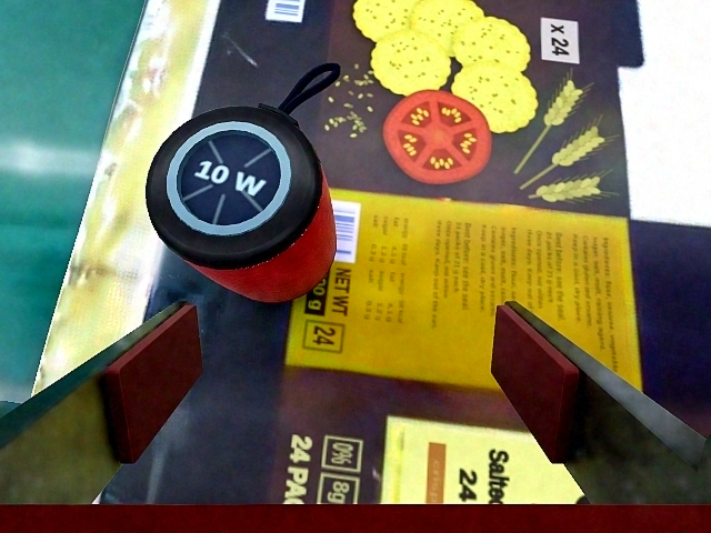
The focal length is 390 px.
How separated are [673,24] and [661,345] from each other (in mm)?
229

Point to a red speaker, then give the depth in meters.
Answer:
[206,192], 0.159 meters

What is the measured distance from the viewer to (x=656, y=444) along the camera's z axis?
6.1 cm

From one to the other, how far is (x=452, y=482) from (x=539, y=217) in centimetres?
16.2

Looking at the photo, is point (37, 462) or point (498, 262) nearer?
point (37, 462)

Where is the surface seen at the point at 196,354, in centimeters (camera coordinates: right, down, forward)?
(-4.9, 2.7, 12.2)

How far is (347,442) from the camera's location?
0.21 metres

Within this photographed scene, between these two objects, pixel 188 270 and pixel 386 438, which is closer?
pixel 386 438

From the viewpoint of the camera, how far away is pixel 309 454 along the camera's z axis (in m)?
0.21

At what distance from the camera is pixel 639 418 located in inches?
2.57

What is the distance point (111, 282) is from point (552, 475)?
0.901 ft

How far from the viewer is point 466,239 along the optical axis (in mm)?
242

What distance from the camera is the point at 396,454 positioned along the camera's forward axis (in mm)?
212

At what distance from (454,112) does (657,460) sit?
24.5cm

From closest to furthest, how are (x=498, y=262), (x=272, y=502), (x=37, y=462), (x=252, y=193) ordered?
(x=37, y=462) < (x=252, y=193) < (x=272, y=502) < (x=498, y=262)

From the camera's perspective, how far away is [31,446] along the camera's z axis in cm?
6.4

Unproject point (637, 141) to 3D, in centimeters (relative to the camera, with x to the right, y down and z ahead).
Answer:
(18.3, -8.1, 25.6)

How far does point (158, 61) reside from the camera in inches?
11.12
